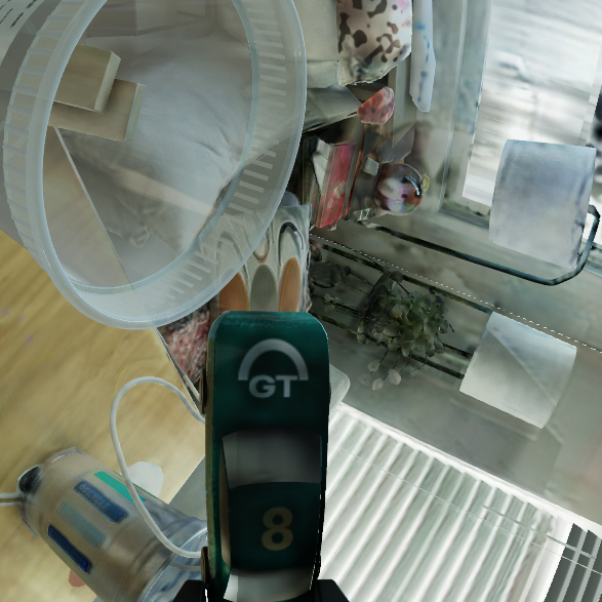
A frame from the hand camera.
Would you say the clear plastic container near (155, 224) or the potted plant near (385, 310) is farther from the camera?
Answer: the potted plant
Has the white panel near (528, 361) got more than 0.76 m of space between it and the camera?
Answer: yes
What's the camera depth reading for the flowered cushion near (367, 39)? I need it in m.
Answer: about 1.16 m
